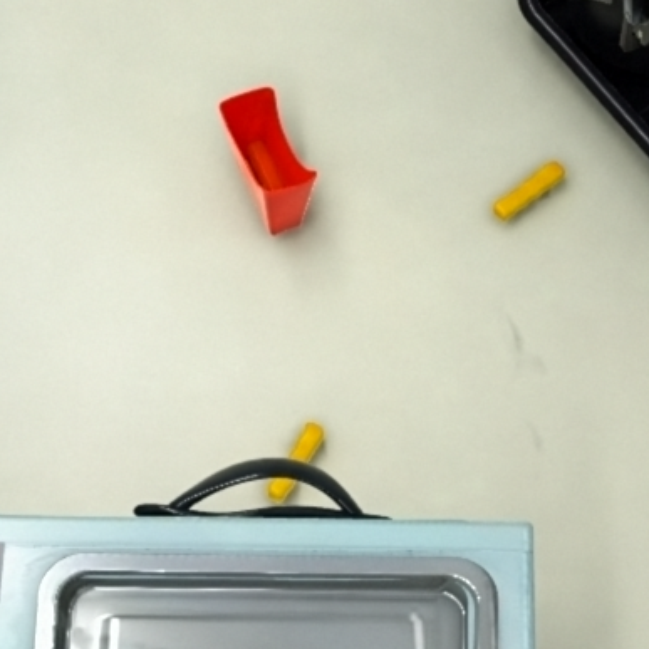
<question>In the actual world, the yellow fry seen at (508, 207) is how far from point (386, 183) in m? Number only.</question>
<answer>0.08</answer>
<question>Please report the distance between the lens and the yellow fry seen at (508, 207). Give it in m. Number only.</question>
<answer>1.50</answer>
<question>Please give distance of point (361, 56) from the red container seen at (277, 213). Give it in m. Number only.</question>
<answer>0.15</answer>
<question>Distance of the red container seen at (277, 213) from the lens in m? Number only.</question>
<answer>1.47</answer>
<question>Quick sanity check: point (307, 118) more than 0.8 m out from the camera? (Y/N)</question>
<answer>Y</answer>
